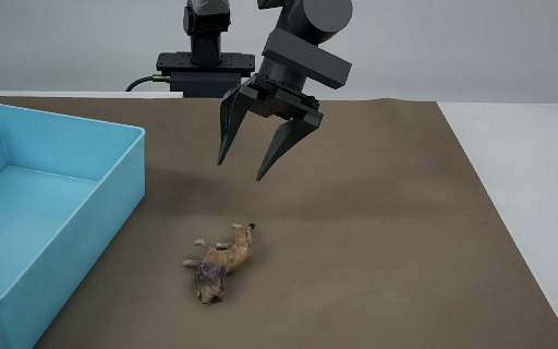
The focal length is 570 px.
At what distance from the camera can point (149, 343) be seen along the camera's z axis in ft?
1.994

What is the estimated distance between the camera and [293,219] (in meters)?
0.783

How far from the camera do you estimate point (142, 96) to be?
1061mm

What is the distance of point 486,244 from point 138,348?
0.460 m

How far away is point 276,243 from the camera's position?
74.2 centimetres

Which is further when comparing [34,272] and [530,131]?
[530,131]

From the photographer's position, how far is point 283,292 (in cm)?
67.3

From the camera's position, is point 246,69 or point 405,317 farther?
point 246,69

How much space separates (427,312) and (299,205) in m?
0.238

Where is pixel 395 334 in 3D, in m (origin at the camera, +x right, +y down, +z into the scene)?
(0.128, 0.176, 0.629)

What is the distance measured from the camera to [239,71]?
115.1 centimetres

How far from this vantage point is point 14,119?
807 millimetres

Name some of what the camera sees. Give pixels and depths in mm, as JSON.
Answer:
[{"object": "brown lion toy", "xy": [209, 279], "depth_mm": 646}]

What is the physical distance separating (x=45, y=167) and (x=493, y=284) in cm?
63.9

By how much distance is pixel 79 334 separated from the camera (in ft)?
2.013

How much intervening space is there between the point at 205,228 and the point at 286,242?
110 mm

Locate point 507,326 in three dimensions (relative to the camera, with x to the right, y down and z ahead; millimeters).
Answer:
(258, 172, 644)

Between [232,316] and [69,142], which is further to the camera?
[69,142]
